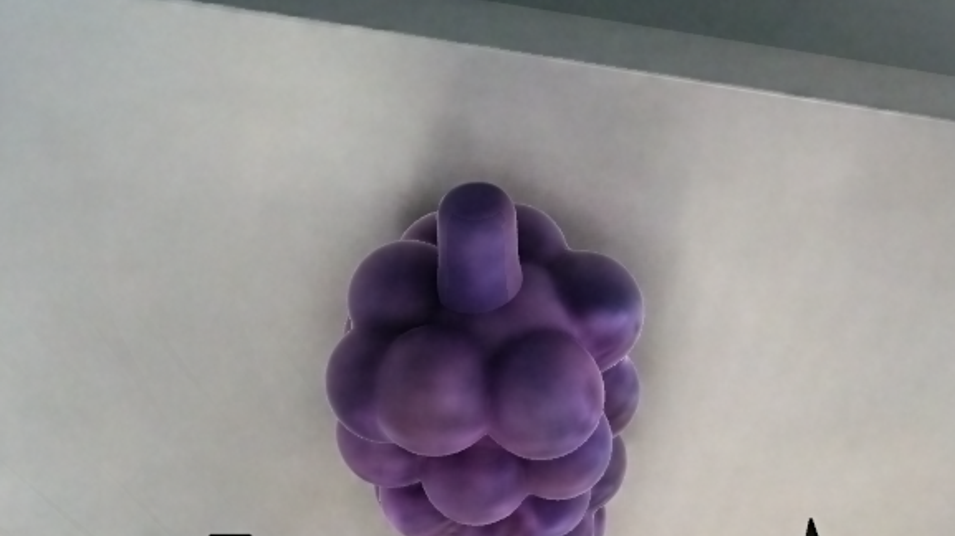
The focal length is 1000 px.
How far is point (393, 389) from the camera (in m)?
0.110
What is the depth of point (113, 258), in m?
0.144
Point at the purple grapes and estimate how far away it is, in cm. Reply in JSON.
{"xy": [495, 341], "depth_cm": 11.4}
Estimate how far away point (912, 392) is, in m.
0.157
